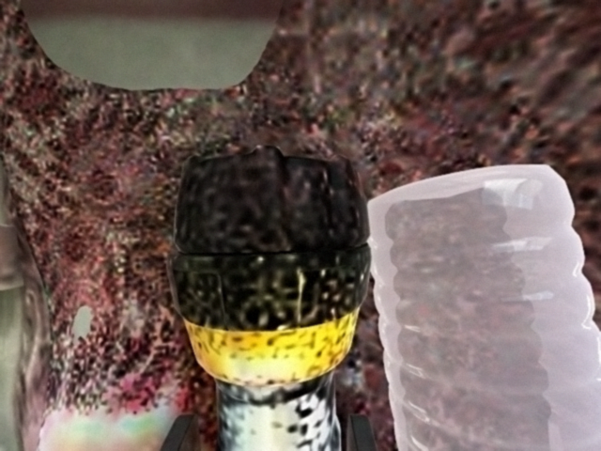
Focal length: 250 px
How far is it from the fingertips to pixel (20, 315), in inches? 5.4 in
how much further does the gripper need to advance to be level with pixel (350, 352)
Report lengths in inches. 0.7 in
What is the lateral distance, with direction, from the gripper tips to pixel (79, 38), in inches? 3.0 in to the left
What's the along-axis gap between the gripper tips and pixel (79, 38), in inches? 1.2 in
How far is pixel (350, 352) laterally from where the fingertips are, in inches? 1.3 in to the right
